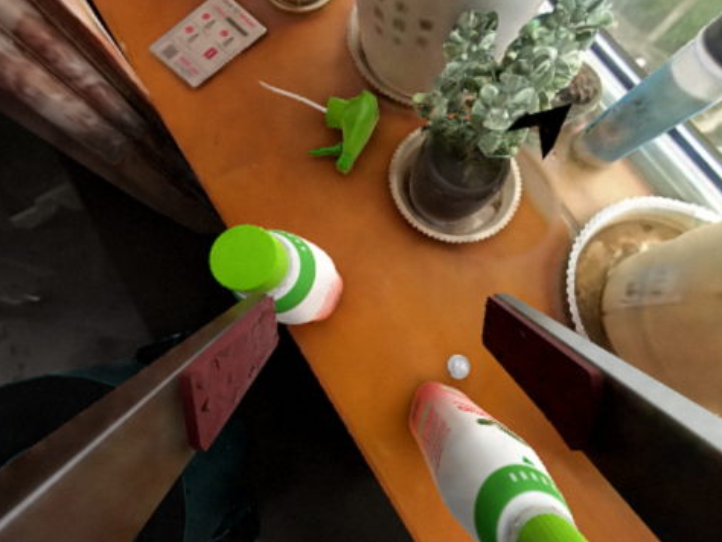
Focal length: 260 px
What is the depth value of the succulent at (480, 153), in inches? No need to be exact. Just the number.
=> 11
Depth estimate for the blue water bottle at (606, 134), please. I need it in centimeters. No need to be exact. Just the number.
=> 29
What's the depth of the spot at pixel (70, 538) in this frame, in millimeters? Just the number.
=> 29
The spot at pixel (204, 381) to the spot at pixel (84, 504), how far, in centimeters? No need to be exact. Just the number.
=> 2
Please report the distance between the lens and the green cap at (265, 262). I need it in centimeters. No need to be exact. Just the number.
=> 12
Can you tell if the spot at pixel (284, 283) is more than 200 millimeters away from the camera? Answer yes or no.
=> No
